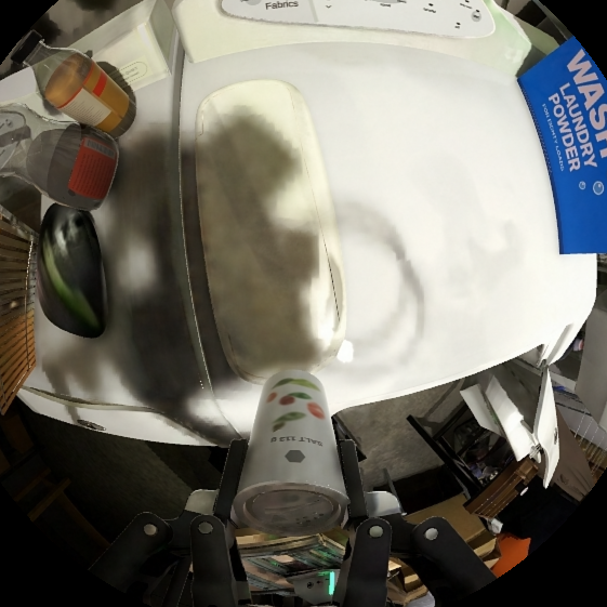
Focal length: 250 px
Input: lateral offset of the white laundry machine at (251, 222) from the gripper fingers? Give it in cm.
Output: About 4.0 centimeters to the left.
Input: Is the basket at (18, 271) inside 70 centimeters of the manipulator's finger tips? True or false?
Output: True.
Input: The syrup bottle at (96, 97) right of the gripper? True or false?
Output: False.
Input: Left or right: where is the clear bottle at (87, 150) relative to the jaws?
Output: Confirmed: left.
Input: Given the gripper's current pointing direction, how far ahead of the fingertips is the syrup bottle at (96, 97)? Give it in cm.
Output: 13.6 centimeters more.
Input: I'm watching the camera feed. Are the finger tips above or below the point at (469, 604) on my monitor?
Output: In the photo, the finger tips are above the point at (469, 604).
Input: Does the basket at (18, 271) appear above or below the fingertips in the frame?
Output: In the frame, the basket at (18, 271) is above the fingertips.
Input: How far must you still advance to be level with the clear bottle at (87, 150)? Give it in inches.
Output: Roughly 5.4 inches.
